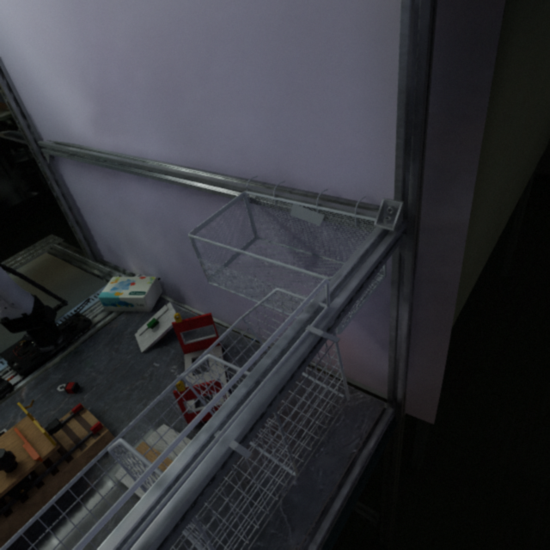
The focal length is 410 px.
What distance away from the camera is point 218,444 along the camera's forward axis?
12.67 inches

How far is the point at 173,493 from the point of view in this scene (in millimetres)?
297

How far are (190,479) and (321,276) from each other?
0.877ft

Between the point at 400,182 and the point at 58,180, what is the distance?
101.4 cm

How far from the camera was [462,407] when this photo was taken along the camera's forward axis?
157.1cm

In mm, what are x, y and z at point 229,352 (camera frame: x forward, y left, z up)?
(932, 103, -178)

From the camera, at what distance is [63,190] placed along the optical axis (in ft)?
3.848

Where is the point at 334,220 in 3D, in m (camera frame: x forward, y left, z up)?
(0.618, -0.090, 0.083)

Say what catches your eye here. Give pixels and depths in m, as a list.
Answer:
- white mesh basket (295,211): 0.654 m
- colourful patterned tissue box (150,289): 1.081 m

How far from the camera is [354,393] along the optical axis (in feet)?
2.642

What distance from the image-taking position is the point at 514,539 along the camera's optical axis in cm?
121.6

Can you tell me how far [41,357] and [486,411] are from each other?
4.954ft

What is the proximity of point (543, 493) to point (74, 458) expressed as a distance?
54.78 inches

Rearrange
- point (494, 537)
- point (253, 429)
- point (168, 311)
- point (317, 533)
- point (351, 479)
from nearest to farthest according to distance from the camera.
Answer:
point (253, 429), point (317, 533), point (351, 479), point (168, 311), point (494, 537)

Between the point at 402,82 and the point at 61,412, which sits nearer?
the point at 402,82

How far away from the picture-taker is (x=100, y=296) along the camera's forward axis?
1079mm

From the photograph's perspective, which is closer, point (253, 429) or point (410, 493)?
point (253, 429)

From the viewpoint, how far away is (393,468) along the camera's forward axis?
3.085 ft
